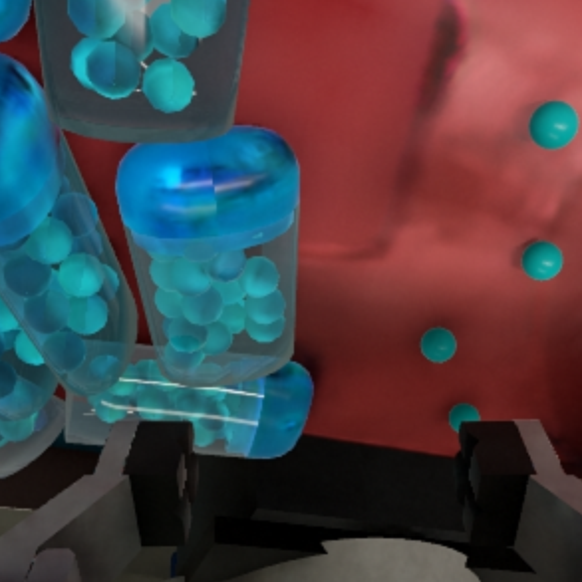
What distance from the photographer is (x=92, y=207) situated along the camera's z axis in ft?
0.488

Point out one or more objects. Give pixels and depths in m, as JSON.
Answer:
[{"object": "filled capped tube", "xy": [205, 289], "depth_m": 0.154}]

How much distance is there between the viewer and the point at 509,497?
4.61 inches

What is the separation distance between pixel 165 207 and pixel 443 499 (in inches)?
9.29

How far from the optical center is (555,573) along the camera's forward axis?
0.114m

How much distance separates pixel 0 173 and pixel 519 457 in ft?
0.330

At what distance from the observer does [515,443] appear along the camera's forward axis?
12.1 centimetres

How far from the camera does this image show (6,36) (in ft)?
0.389

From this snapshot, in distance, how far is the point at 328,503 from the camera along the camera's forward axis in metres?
0.294

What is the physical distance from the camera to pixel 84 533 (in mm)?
109

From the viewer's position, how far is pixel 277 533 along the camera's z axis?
0.286m

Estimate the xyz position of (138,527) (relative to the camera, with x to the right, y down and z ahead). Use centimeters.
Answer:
(-2.7, 4.3, 12.2)

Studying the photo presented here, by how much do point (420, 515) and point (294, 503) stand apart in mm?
62

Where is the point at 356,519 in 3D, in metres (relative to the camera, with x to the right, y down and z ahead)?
(0.029, 0.100, 0.293)

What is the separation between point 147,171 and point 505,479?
0.088 meters
